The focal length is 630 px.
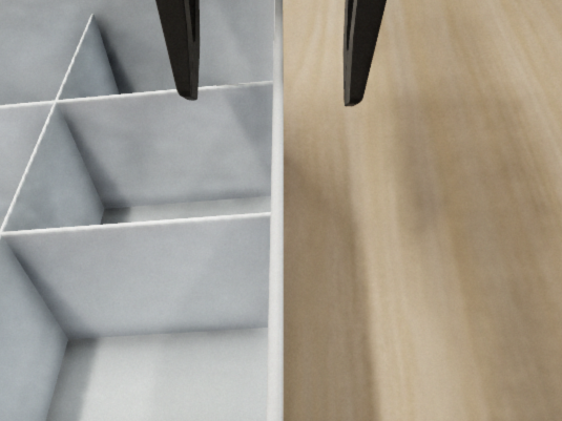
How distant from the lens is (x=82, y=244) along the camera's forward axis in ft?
0.57

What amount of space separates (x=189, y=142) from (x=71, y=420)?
0.10m

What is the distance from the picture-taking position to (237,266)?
0.594ft

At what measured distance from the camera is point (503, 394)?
18.8cm

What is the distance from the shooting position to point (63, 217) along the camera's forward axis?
21.2cm

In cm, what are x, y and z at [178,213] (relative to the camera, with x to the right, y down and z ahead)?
(-4.0, 0.1, 24.5)

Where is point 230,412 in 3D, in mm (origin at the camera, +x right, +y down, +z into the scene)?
(-15, 59, 184)

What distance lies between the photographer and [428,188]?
252 millimetres

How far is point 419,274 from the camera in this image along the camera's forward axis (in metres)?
0.22

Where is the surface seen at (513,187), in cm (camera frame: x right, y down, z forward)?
(9.1, -0.9, 24.8)

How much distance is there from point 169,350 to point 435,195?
119 millimetres

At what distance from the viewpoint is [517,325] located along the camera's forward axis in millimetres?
204

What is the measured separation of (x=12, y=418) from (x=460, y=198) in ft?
0.57

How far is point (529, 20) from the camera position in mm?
332

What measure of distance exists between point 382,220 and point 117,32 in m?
0.13

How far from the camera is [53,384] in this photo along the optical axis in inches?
7.68

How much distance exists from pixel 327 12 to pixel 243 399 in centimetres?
24.5
